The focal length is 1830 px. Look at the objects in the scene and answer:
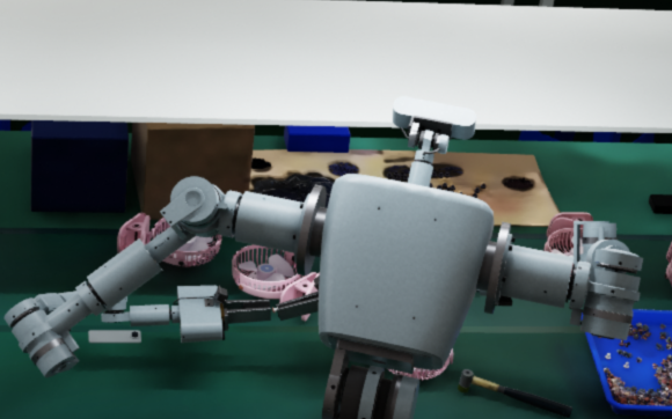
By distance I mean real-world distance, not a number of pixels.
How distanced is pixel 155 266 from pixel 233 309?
38.9cm

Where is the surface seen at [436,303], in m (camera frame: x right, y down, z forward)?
(0.174, 0.164, 3.195)

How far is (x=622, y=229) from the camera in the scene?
14.666ft

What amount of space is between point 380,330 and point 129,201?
1.32 metres

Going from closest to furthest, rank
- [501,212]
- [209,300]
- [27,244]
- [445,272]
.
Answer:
[445,272]
[209,300]
[27,244]
[501,212]

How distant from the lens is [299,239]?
3256 millimetres

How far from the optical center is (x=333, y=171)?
4.56 metres

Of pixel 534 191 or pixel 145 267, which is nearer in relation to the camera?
pixel 145 267

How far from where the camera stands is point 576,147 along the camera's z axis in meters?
4.80

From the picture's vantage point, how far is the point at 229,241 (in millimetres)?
4252

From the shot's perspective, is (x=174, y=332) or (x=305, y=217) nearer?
(x=305, y=217)

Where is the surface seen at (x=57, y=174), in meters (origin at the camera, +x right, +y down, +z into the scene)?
(-0.642, -0.081, 4.228)

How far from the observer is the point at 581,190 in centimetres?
461.2

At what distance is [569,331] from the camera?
13.374 feet

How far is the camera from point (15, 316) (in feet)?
11.08

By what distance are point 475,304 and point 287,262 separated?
1.421 ft

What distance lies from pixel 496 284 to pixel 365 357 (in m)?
0.27
